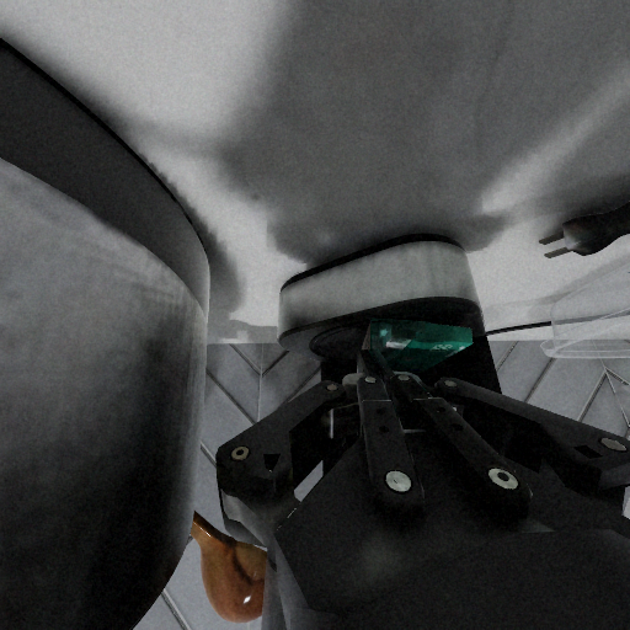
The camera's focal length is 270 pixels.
Of pixel 466,158 and the black power cord at 594,227, the lower depth value goes to pixel 466,158.
Pixel 624,144 has a depth from the camera of 0.112m.
Of the pair pixel 234,180 and pixel 137,528, the one farther out is pixel 234,180.
The estimated depth of pixel 23,76 from the camera is 0.080m.
